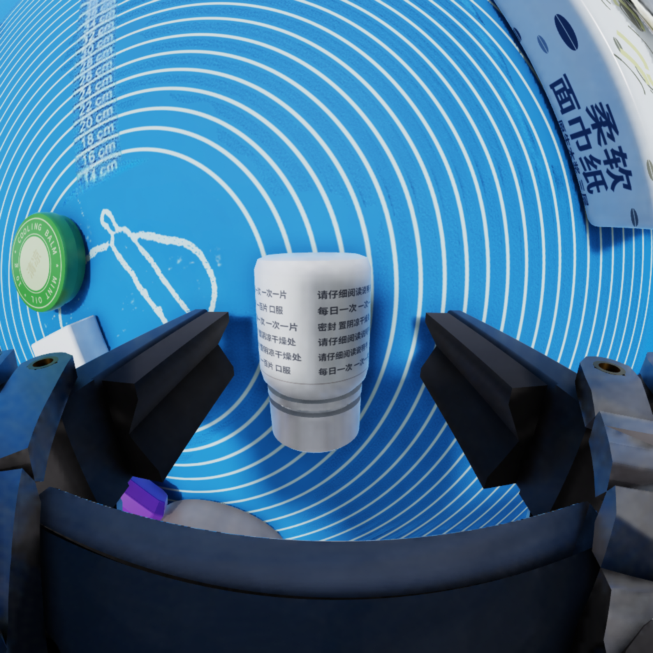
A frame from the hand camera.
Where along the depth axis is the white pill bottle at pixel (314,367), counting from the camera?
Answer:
0.089 m
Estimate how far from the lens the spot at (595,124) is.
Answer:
0.074 m
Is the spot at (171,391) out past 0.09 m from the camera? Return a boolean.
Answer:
False
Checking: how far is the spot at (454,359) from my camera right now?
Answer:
0.078 m
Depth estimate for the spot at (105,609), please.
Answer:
0.011 m
